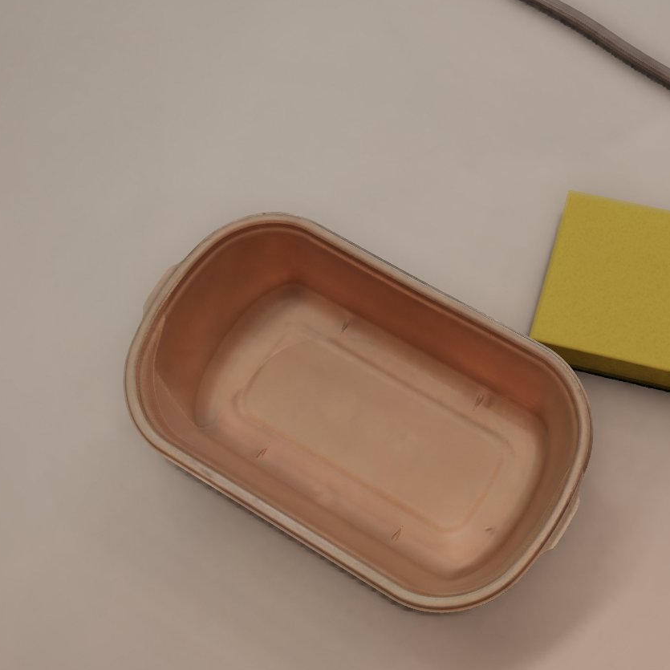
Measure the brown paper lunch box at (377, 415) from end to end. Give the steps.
Real size ≈ 19.4 cm
Endpoints: (159, 279), (564, 531)
Apparent size = sqrt((564 - 159)^2 + (531 - 279)^2) = 477 px
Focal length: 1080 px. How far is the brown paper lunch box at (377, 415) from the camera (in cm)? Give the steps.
Distance from the camera = focal length * real size / apparent size = 1080 * 19.4 / 477 = 43.9 cm
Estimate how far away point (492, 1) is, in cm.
53.0
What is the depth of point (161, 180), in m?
0.515
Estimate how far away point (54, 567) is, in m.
0.467
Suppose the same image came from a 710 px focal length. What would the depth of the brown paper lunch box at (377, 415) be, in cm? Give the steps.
Distance from the camera = focal length * real size / apparent size = 710 * 19.4 / 477 = 28.9 cm
